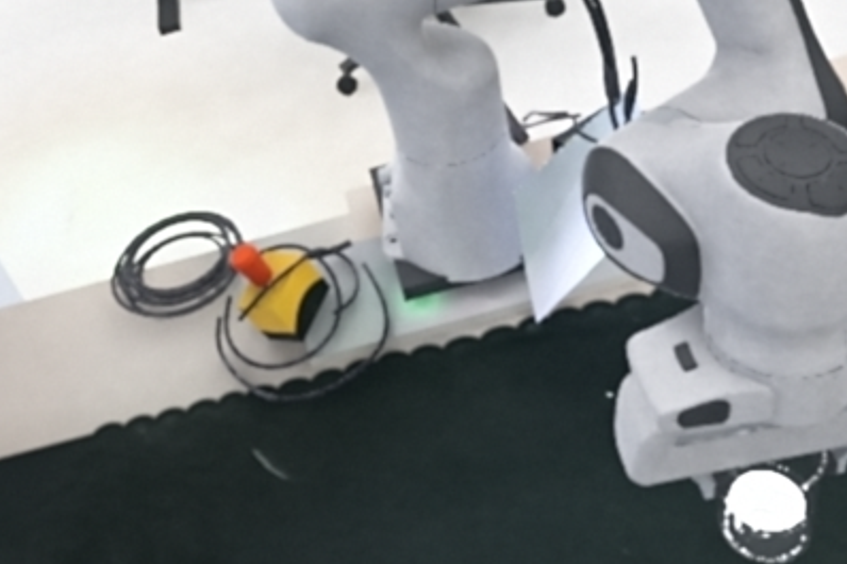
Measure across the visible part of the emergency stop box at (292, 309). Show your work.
Real span ≈ 8.3 cm
Edge pixels: (266, 336), (323, 279)
Span in pixels = sqrt((323 - 266)^2 + (336 - 279)^2) = 81 px
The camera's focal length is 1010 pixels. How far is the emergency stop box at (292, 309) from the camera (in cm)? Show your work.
Distance = focal length * real span / span in pixels = 1010 * 8.3 / 81 = 103.5 cm
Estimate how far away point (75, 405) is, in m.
1.060
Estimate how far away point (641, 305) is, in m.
0.983
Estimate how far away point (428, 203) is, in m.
0.981
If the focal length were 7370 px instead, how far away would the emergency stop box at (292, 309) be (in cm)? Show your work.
Distance = focal length * real span / span in pixels = 7370 * 8.3 / 81 = 755.2 cm
